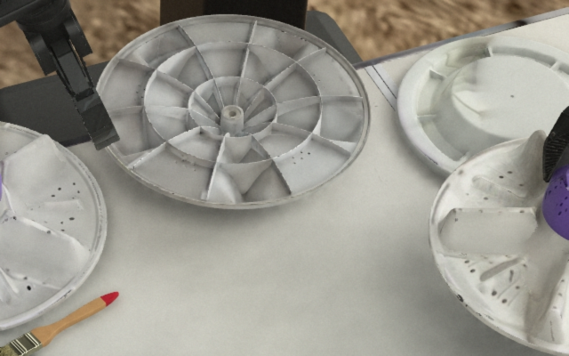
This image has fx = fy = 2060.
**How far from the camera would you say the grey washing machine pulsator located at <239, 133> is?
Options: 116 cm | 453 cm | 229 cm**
229 cm

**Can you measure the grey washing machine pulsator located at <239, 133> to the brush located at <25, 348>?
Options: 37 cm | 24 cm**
37 cm

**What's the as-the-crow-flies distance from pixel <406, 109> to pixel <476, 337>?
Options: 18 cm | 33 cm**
33 cm

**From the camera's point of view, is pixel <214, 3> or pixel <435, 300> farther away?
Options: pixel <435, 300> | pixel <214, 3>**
pixel <214, 3>

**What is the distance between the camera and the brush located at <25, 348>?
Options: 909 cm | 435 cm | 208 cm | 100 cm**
208 cm

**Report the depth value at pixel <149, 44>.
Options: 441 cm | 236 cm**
236 cm

